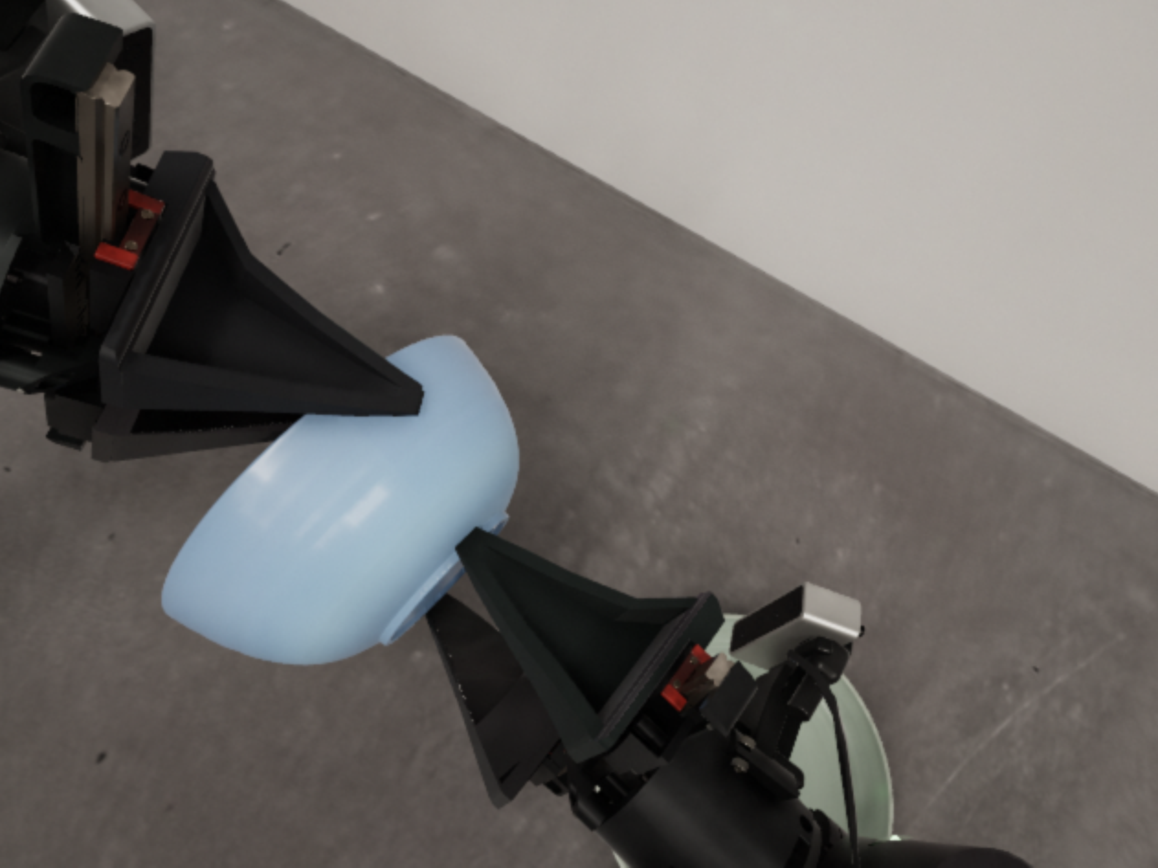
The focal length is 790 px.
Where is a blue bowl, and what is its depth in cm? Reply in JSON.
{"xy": [318, 503], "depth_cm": 22.8}
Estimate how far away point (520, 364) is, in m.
0.631
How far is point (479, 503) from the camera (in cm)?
26.5
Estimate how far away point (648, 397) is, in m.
0.659
